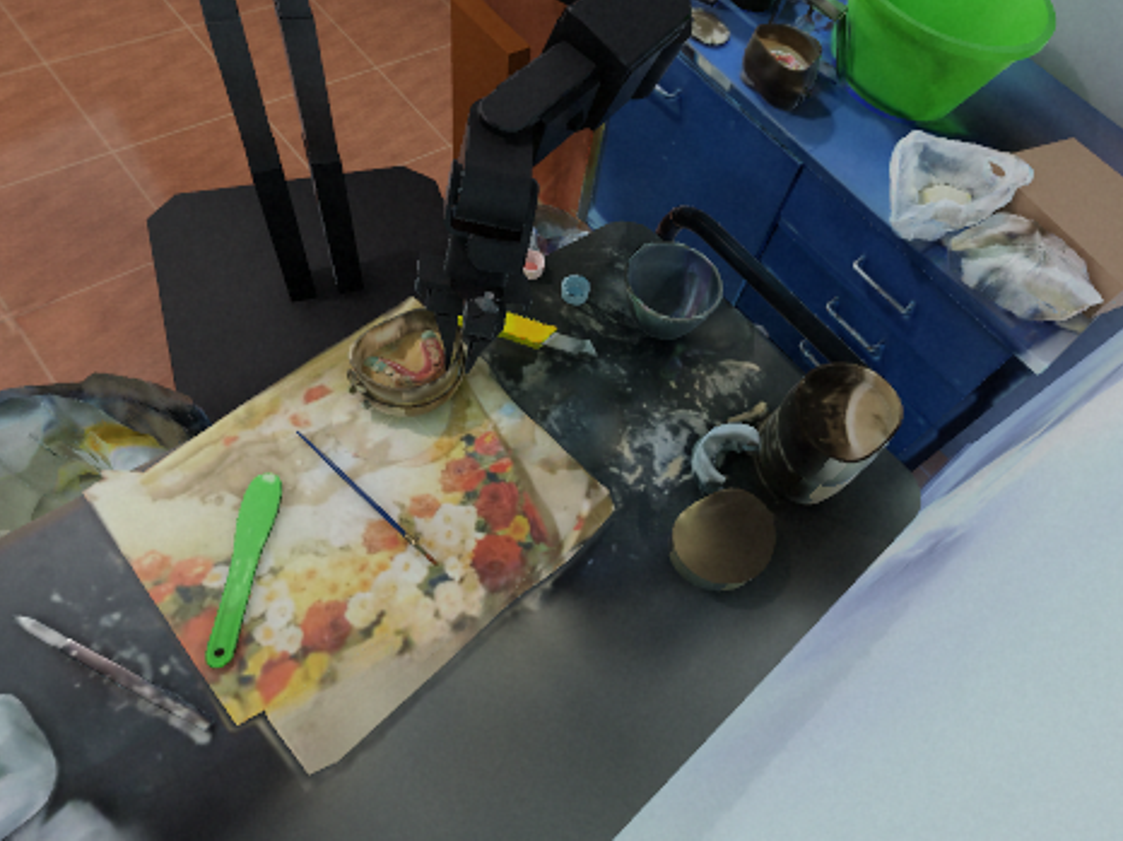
Lengthwise, the plastic bag at x=1037, y=275 comes in at around 18.7 cm.
The white plastic bag at x=6, y=719 lies at roughly 53.8 cm from the camera.
In the comparison between the plastic bag at x=1037, y=275 and the floral printed sheet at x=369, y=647, the closer to the camera is the floral printed sheet.
